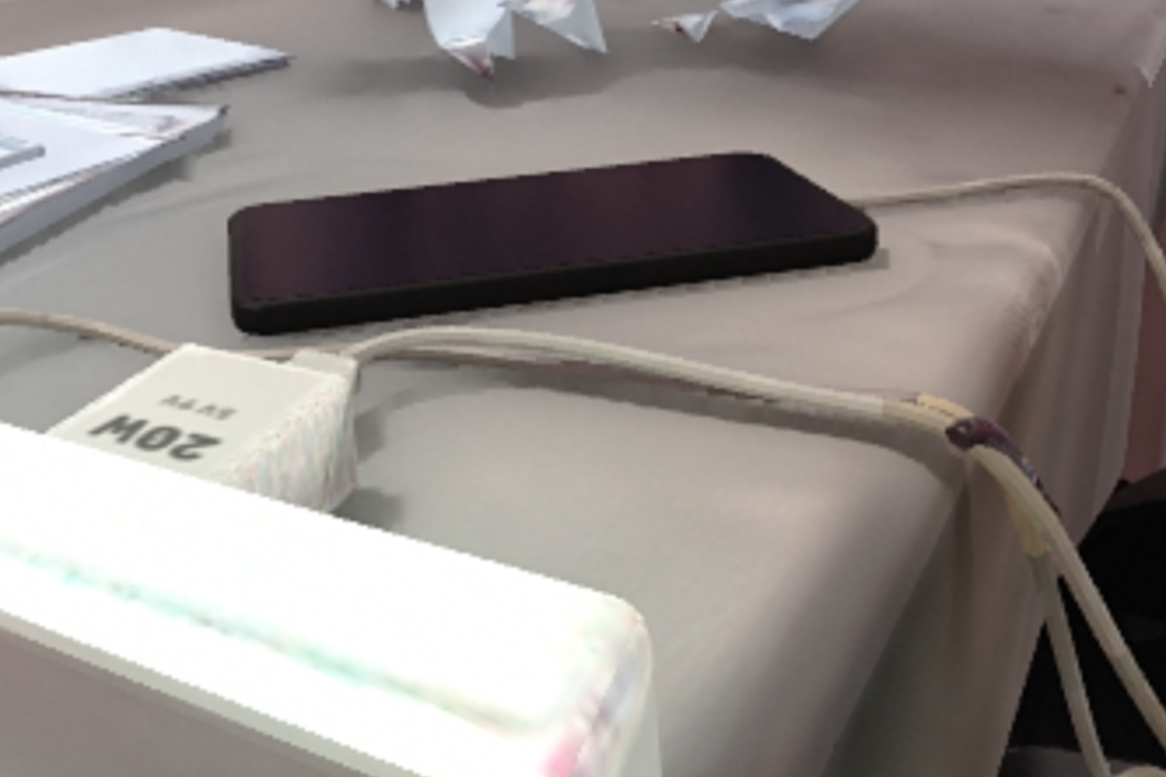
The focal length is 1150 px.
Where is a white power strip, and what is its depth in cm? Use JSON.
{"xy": [243, 740], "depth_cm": 9.7}
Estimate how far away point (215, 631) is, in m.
0.102
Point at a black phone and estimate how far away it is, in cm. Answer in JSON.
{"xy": [667, 246], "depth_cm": 26.3}
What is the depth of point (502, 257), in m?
0.263
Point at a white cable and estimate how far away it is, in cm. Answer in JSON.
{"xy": [1052, 533], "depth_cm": 19.3}
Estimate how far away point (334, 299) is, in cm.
24.8
